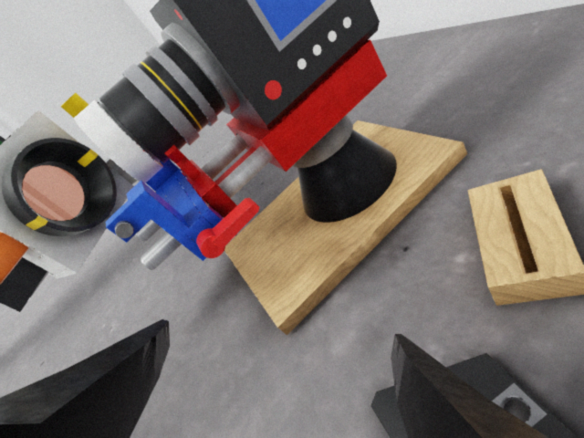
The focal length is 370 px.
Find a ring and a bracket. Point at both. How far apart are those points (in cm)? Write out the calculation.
Ring: pixel (95, 205), depth ≈ 25.6 cm
Bracket: pixel (169, 211), depth ≈ 20.3 cm
Difference across the image ≈ 7.0 cm
Depth difference = 25.6 - 20.3 = 5.3 cm
Straight-line distance = √(difference across the image² + depth difference²) = √(7.0² + 5.3²) = 8.8 cm
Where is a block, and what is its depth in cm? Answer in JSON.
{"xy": [515, 216], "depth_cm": 21.3}
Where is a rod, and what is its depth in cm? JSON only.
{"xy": [234, 145], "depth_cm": 28.1}
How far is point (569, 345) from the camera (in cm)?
16.4
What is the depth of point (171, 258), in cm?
43.9
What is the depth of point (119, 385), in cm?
9.8
